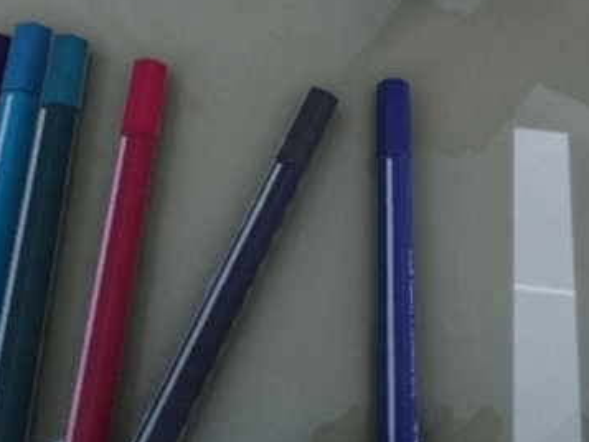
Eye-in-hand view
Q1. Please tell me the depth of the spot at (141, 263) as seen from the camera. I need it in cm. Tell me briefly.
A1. It's 15.3 cm away.

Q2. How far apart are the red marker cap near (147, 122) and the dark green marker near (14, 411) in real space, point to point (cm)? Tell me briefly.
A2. Just about 8.2 cm.

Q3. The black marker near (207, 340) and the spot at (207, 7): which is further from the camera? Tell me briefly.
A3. The spot at (207, 7) is the more distant one.

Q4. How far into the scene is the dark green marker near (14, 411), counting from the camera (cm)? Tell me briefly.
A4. Approximately 14.4 cm.

